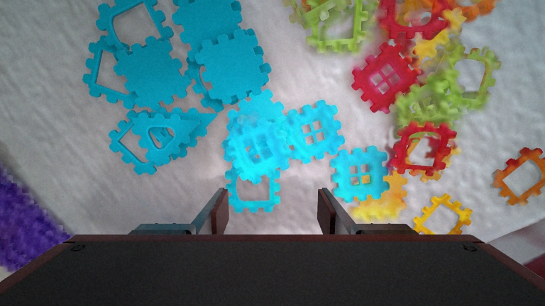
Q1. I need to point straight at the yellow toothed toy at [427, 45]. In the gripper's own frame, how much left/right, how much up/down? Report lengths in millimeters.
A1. Right 136 mm, up 122 mm

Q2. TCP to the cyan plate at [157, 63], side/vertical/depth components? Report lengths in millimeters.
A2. Left 100 mm, up 106 mm, forward 58 mm

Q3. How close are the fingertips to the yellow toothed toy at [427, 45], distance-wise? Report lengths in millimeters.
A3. 193 mm

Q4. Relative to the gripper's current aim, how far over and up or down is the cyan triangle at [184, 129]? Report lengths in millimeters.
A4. Left 81 mm, up 48 mm

